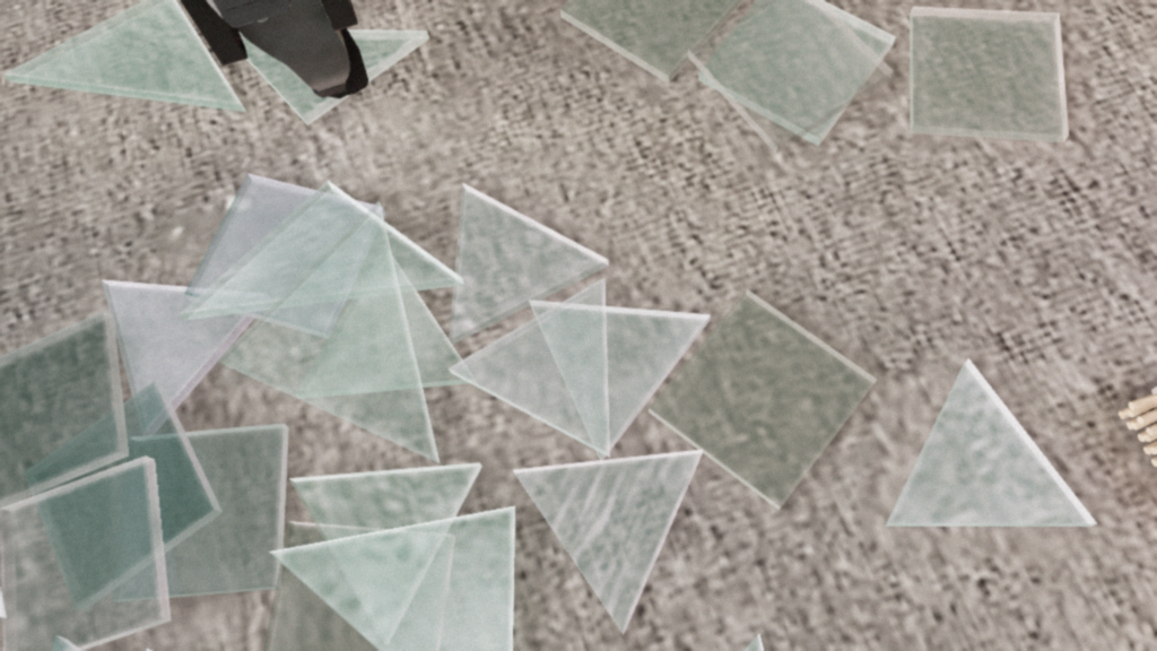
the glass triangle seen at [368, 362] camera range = 30 cm.
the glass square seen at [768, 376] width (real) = 5 cm.
